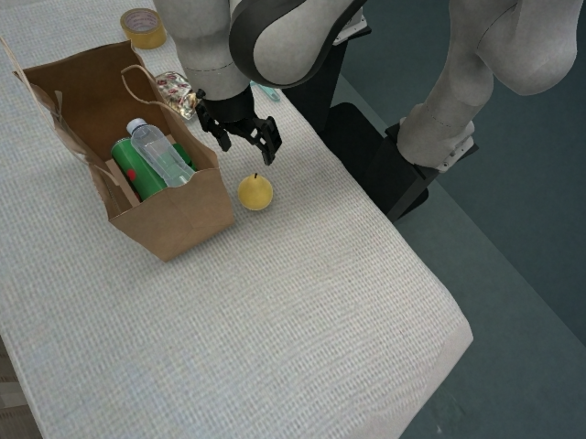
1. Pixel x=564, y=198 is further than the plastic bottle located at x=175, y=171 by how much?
Roughly 110.8 cm
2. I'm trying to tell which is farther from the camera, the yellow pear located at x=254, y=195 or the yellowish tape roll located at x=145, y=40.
The yellowish tape roll
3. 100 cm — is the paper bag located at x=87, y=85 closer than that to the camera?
Yes
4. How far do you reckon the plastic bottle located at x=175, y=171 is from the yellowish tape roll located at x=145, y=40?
Roughly 45.9 cm
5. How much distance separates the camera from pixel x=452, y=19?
Roughly 59.3 cm
